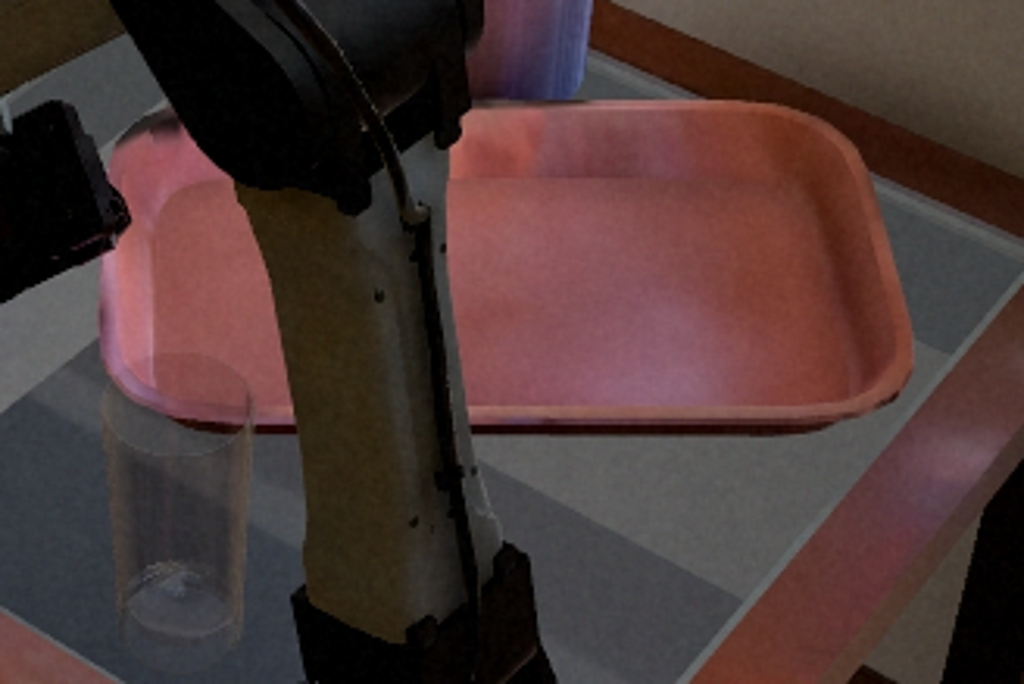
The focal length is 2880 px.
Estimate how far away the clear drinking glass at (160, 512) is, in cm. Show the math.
Physical span ≈ 5.7 cm
Edge pixels: (110, 512), (246, 512)
Apparent span = 246 - 110 = 136 px
Distance from the camera = focal length · physical span / apparent span = 2880 · 5.7 / 136 = 120.7 cm
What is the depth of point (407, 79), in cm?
94.3
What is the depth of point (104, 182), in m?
1.265
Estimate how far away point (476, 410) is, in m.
1.313
